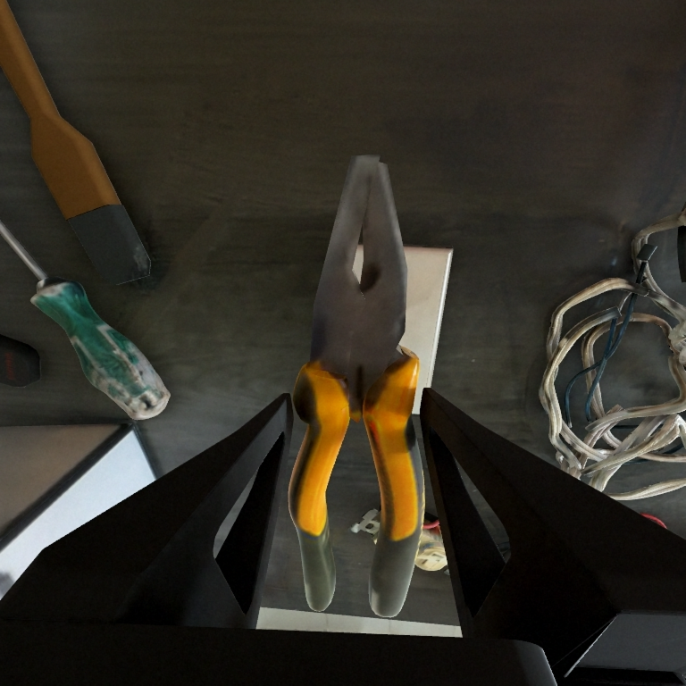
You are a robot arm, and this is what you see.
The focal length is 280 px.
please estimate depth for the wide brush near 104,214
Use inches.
The camera is 7.0 inches from the wide brush near 104,214.

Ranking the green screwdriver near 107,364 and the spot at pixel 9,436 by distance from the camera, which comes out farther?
The spot at pixel 9,436 is the more distant one.

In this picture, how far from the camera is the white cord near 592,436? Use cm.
Roughly 20.7 centimeters from the viewpoint.

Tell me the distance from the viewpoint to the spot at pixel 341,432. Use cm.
It's about 10.7 centimeters away.

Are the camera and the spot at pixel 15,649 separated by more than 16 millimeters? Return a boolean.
true

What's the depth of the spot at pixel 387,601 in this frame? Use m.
I'd say 0.140 meters.

